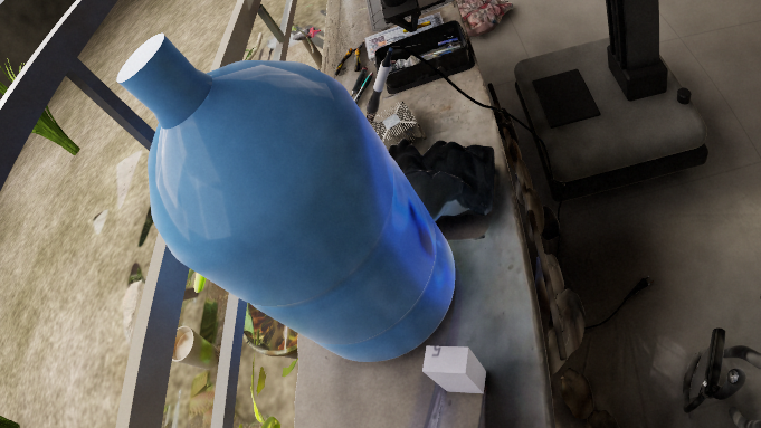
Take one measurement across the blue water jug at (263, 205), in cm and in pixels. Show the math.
Real span: about 22.0 cm
Endpoints: (180, 261), (375, 131)
Span in pixels = sqrt((375 - 180)^2 + (261 - 131)^2) = 234 px
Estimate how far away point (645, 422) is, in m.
0.81
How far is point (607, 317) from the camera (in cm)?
98.4
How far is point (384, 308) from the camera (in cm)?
50.9
